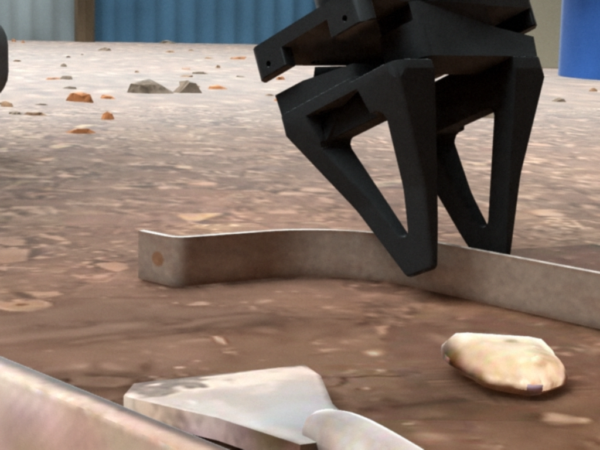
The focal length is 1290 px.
[request] How much further from the camera does the grey bent flat bar at pixel <542, 282> appear to be than the cream-white angular chunk at pixel <520, 359>, in cm? Leave out the unit.
[reply] 9.8
[request] Can you measure the grey bent flat bar at pixel <542, 282> to the cream-white angular chunk at pixel <520, 359>, in cm? Leave out the unit.
[reply] 10.3
[request] Estimate how far from the lens pixel <179, 120> is. Use cm. Leave out the unit.
[reply] 132.3
[request] How far apart are pixel <447, 391> and pixel <179, 120> in real space, point to point, in cm? Leave out the unit.
[reply] 97.6
[request] hey which is further back, pixel <154, 79> or pixel <144, 353>
[reply] pixel <154, 79>
